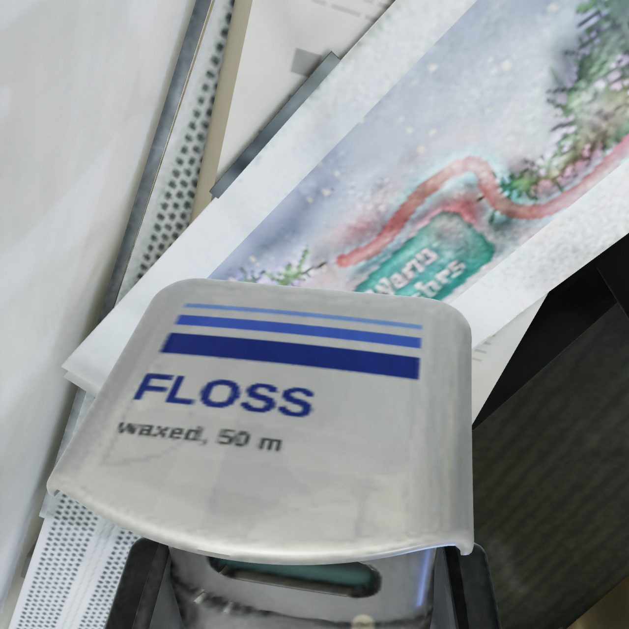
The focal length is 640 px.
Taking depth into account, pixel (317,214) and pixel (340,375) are seventeen centimetres apart.
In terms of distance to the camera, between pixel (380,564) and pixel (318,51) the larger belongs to pixel (318,51).
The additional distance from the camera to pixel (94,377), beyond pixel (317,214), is five centimetres.
